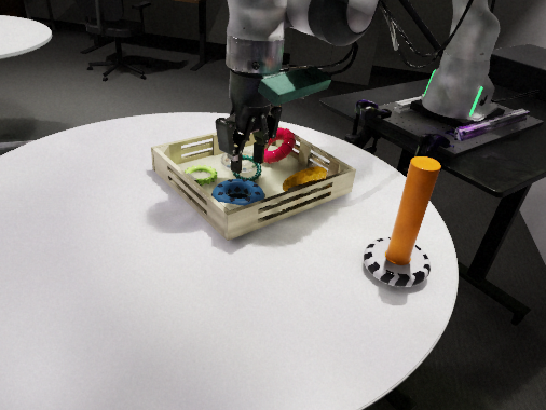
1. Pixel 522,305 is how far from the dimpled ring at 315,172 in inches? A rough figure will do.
69 in
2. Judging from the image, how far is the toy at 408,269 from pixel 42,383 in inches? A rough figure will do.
20 in
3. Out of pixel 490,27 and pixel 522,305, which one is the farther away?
pixel 522,305
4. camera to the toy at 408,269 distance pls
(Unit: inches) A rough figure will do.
26 in
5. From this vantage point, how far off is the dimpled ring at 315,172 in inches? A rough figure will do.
31 in
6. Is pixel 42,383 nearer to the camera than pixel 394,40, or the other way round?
pixel 42,383
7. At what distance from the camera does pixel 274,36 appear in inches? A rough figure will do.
25 in
